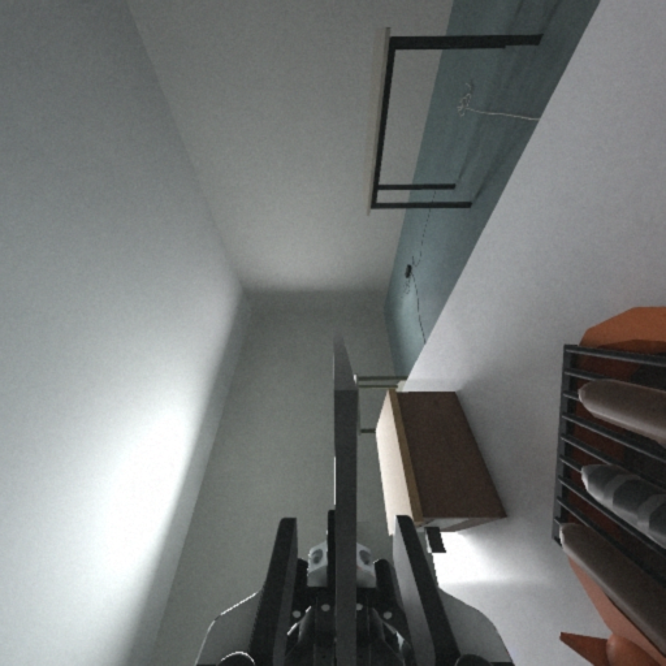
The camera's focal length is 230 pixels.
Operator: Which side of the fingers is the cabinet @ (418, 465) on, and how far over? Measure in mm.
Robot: 125 to the right
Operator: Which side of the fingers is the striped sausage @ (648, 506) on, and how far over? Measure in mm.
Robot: 142 to the right
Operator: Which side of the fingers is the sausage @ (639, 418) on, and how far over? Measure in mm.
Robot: 140 to the right
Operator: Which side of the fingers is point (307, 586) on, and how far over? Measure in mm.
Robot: 21 to the left
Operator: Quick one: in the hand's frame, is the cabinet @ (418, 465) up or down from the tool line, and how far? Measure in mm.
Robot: 159 down
